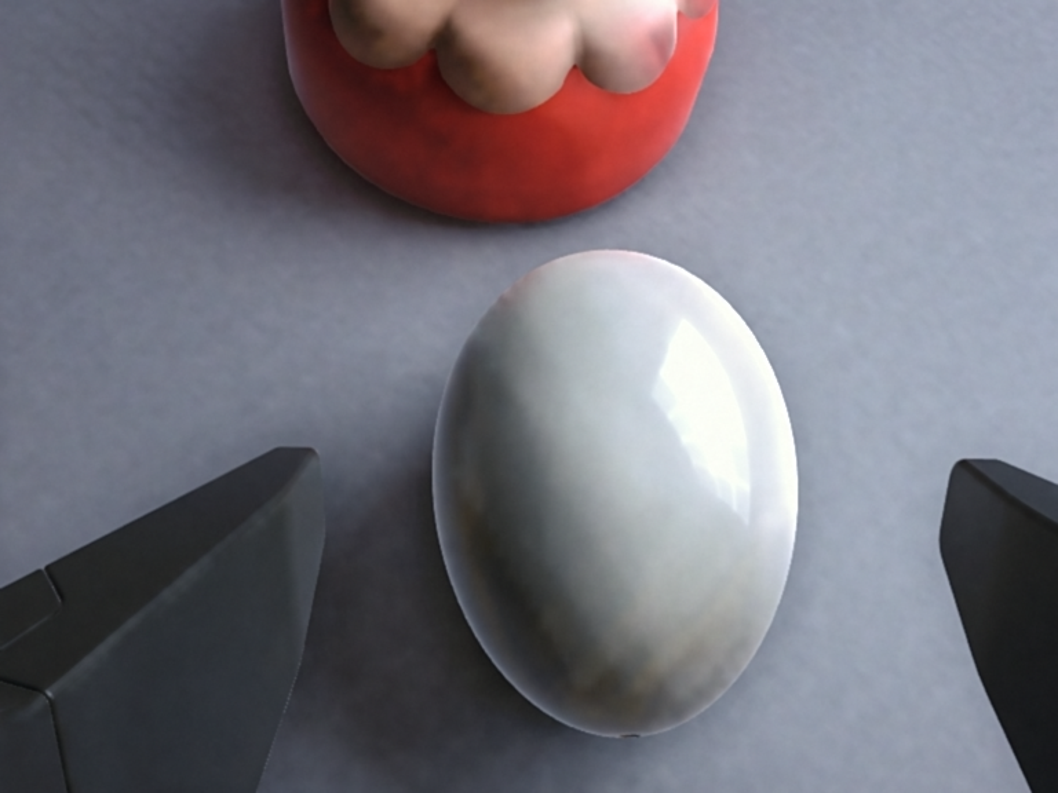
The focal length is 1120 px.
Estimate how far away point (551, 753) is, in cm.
13.3
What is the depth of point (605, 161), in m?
0.158
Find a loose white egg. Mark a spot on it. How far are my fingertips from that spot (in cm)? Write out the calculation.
Where the fingertips would meet: pixel (631, 503), depth ≈ 11.3 cm
Loose white egg: pixel (610, 558), depth ≈ 10.6 cm
Ahead = object depth − fingertip depth = 10.6 − 11.3 = -0.7 cm
Right of the fingertips ≈ -0.3 cm
Down from the fingertips ≈ 0.5 cm
Total distance = √(ahead² + right² + down²) = √((-0.7)² + (-0.3)² + 0.5²) = 0.9 cm
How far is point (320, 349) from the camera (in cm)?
15.4
